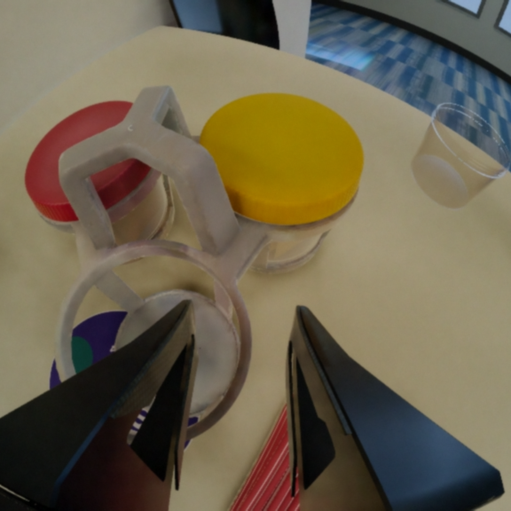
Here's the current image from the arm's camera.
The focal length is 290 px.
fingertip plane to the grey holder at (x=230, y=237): 4.5 cm
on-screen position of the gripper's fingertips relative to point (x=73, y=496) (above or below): Above
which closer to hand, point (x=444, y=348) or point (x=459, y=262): Point (x=444, y=348)
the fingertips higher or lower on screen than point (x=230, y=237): Lower
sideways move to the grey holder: Left: 0.8 cm
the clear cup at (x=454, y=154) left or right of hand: Right
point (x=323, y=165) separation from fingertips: 8.6 cm
